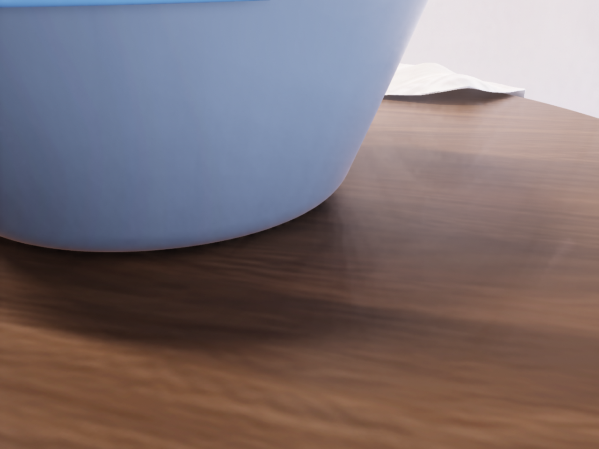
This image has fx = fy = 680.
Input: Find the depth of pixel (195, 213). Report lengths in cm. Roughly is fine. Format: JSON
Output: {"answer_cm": 16}
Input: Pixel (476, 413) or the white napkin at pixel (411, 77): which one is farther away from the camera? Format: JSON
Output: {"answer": "white napkin at pixel (411, 77)"}
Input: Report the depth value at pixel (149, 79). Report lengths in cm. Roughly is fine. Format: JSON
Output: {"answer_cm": 14}
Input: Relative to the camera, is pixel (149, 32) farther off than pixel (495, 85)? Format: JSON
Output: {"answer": false}
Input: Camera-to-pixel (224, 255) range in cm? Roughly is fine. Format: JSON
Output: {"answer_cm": 18}
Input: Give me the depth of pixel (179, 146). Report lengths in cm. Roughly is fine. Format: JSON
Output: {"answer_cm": 15}
